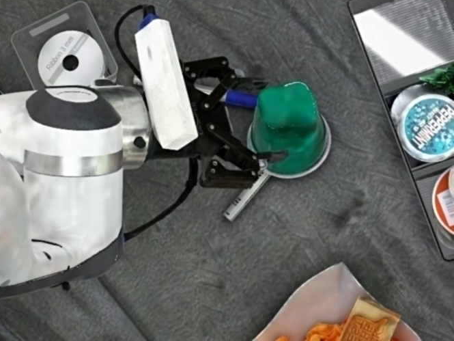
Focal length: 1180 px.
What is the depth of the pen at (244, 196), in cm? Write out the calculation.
Physical size ~ 7.2 cm
Edges: (226, 218), (265, 172)
Apparent size = sqrt((265 - 226)**2 + (218 - 172)**2) = 60 px
Distance from the camera = focal length * physical size / apparent size = 1180 * 7.2 / 60 = 141.6 cm
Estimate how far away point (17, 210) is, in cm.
92.2
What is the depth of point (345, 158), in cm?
144.2
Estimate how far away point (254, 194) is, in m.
1.43
